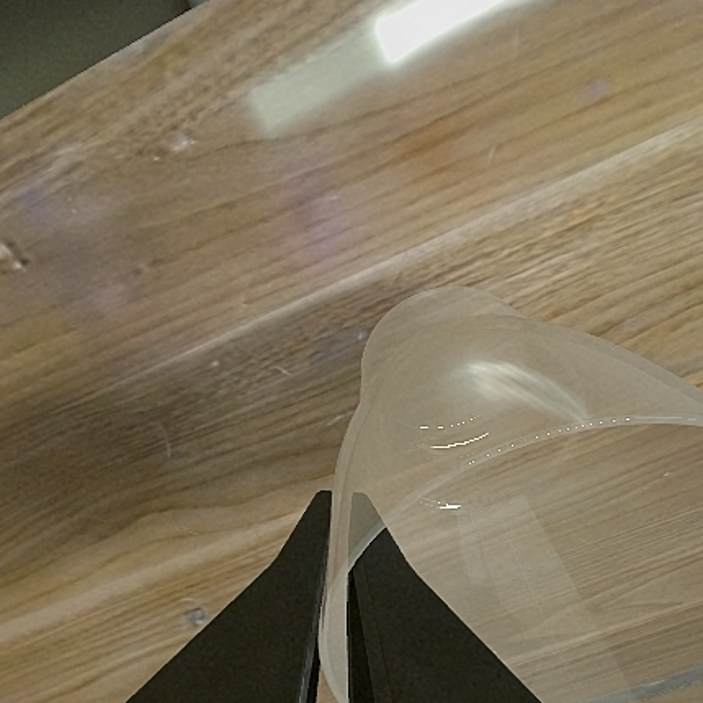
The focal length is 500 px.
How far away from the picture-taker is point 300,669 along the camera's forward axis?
54mm

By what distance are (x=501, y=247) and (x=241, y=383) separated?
12.9 centimetres

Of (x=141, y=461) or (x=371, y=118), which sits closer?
(x=371, y=118)

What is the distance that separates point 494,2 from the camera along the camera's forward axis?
17.6cm

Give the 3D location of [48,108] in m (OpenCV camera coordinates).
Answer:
(-0.110, -0.088, 0.178)

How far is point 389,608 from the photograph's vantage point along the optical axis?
6.6 cm

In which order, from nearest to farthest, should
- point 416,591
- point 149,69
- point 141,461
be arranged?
point 416,591 → point 149,69 → point 141,461

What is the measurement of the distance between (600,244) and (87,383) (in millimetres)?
233

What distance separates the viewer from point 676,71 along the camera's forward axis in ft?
0.621

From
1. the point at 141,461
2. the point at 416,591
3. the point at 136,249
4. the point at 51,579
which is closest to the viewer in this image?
the point at 416,591

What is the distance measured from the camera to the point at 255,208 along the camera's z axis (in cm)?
19.9

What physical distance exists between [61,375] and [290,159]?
14.0 centimetres

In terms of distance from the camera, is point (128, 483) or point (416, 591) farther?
point (128, 483)

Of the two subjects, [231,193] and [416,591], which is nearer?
[416,591]

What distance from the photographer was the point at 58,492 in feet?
0.825

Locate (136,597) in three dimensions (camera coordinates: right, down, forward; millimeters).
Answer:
(-125, 143, 287)

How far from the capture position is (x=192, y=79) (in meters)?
0.178

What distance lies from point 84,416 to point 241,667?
214 mm

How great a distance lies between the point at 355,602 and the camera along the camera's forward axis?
9.8 centimetres

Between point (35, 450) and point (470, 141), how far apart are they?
0.791 ft

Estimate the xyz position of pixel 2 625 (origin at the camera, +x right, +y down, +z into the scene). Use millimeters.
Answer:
(-207, 162, 290)

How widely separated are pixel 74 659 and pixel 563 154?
0.385 meters

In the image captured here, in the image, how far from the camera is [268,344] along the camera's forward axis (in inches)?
8.83
